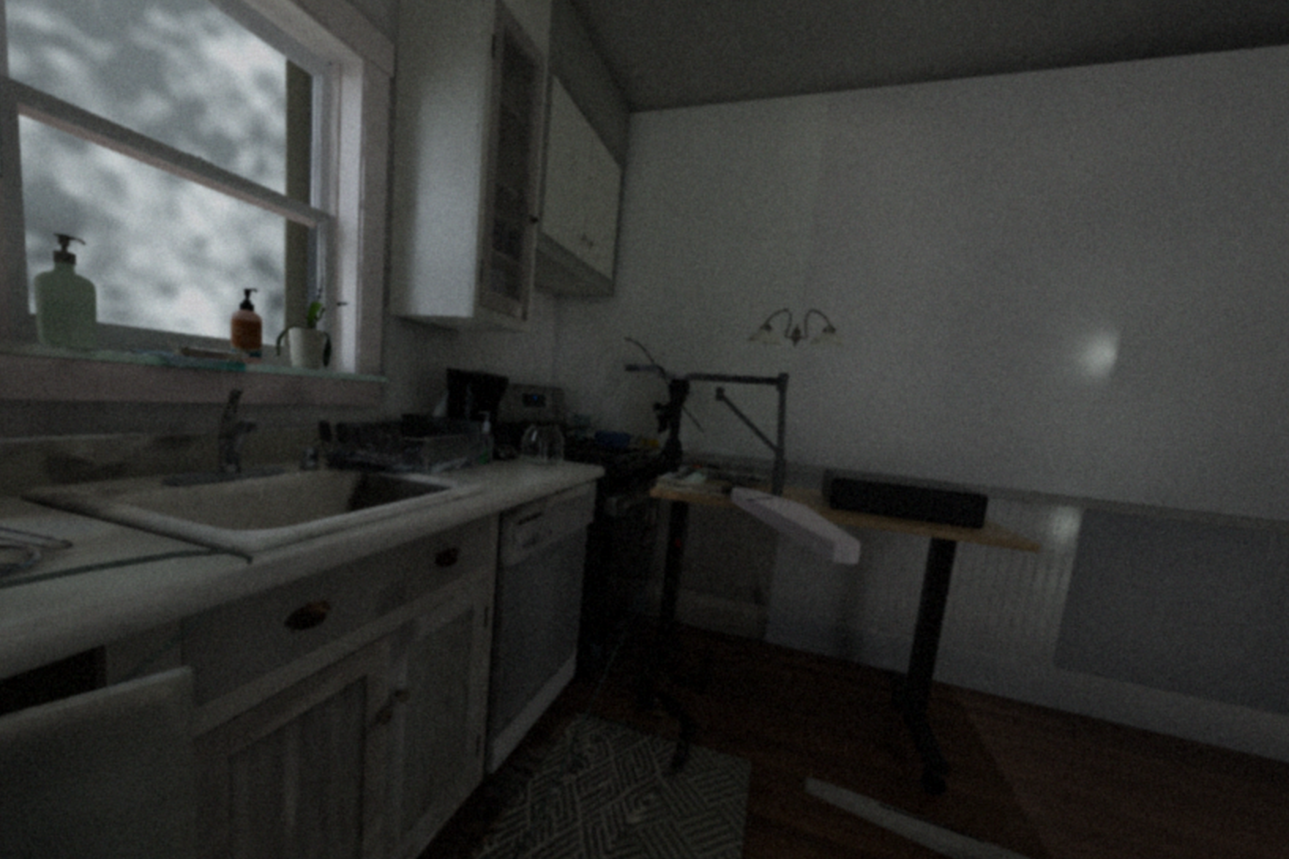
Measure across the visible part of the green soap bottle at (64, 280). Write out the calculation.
Real span ≈ 20.0 cm
Edges: (64, 235), (64, 347)
Apparent span = 347 - 235 = 112 px
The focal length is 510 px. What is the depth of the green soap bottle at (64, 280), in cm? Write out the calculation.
Distance from the camera = focal length * real span / apparent span = 510 * 20.0 / 112 = 91.1 cm
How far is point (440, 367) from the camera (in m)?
1.983
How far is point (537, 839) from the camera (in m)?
1.348
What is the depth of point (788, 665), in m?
2.407
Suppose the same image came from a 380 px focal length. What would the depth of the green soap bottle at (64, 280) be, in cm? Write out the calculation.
Distance from the camera = focal length * real span / apparent span = 380 * 20.0 / 112 = 67.9 cm
